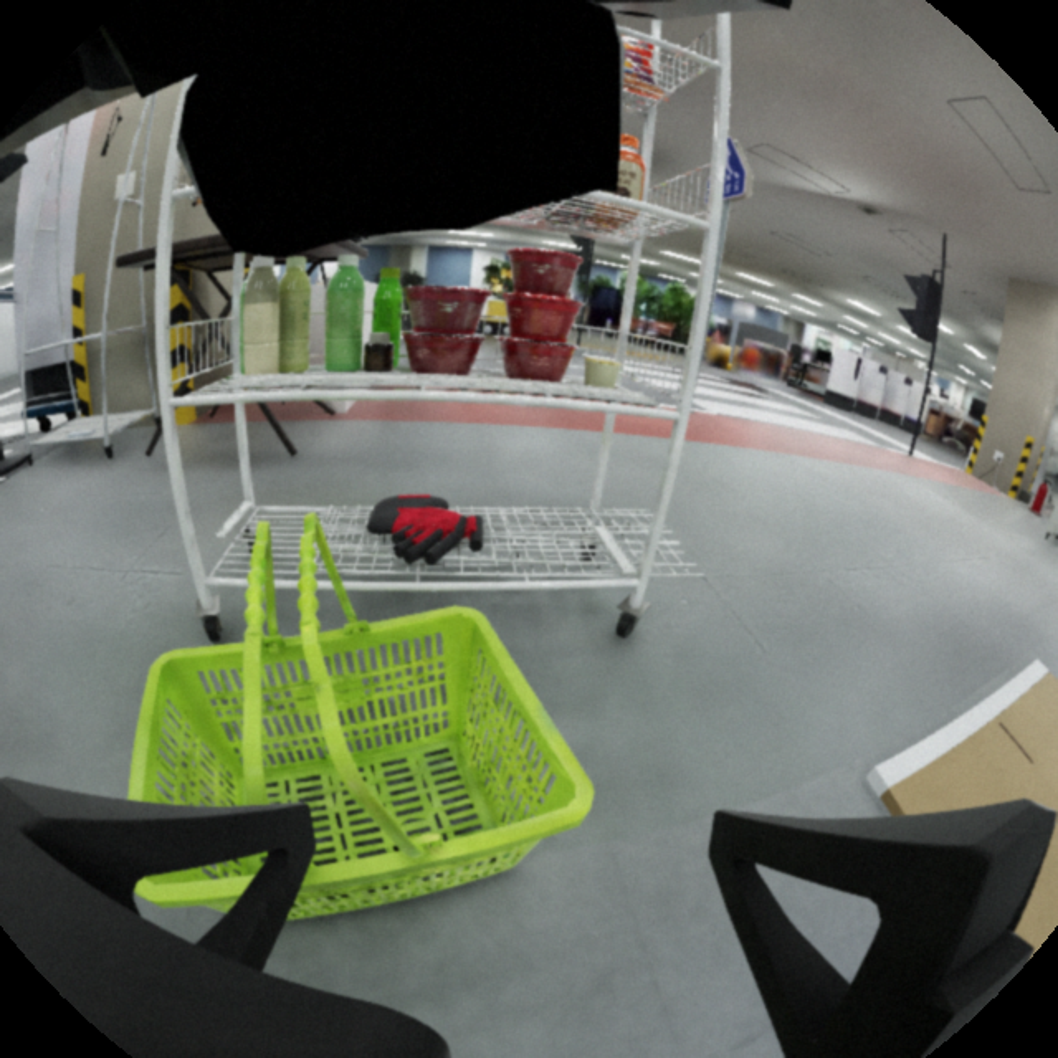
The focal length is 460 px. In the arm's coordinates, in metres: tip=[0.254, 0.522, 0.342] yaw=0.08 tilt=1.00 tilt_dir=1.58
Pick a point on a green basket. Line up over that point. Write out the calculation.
Green basket: at (463, 652)
Spot straight below the gripper: (476, 984)
Offset right in the picture ≈ -0.040 m
Offset up in the picture ≈ 0.317 m
Picture right, in the arm's axes = (cos(yaw), sin(yaw)) = (cos(0.08), sin(0.08)) = (0.997, 0.080)
Picture up, in the arm's axes = (-sin(yaw), cos(yaw)) = (-0.080, 0.997)
Move = offset right · picture right + offset up · picture up = -0.040 · (0.997, 0.080) + 0.317 · (-0.080, 0.997) = (-0.065, 0.313) m
Goal = tip + move = (0.254, 0.522) + (-0.065, 0.313) = (0.189, 0.835) m
Length of the move = √((-0.065)² + 0.313²) = 0.320 m
Lined up before moving (within 0.02 m)? 0.320 ≥ 0.02, so no
